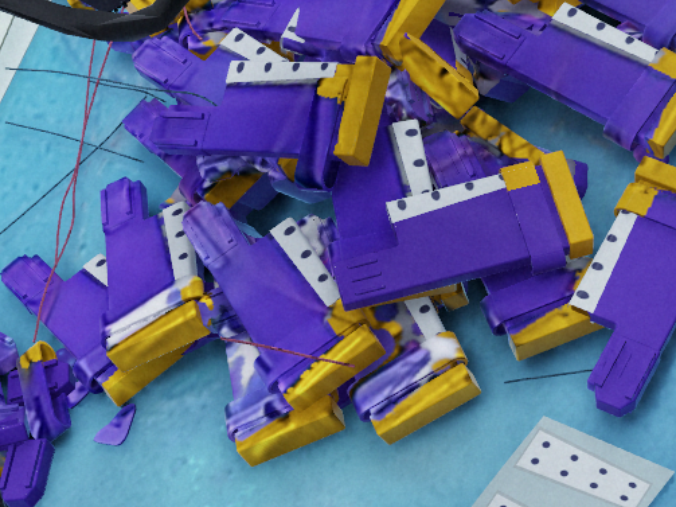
(1) Along the viewing direction, how far away is pixel (598,121), in inches? Tell me briefly.
Solution: Pixel (598,121) sits about 27.4in away.
(2) Along the viewing direction, how far away is the flat purple plastic component at pixel (360,23), in inches? Tell me briefly.
Solution: The flat purple plastic component at pixel (360,23) sits about 27.7in away.
(3) Along the viewing direction, how far away is the small purple block at pixel (19,472), in inches? Tell me briefly.
Solution: The small purple block at pixel (19,472) sits about 27.5in away.
(4) Along the viewing direction, how far away is pixel (393,119), in inches? Tell me briefly.
Solution: Pixel (393,119) sits about 27.5in away.
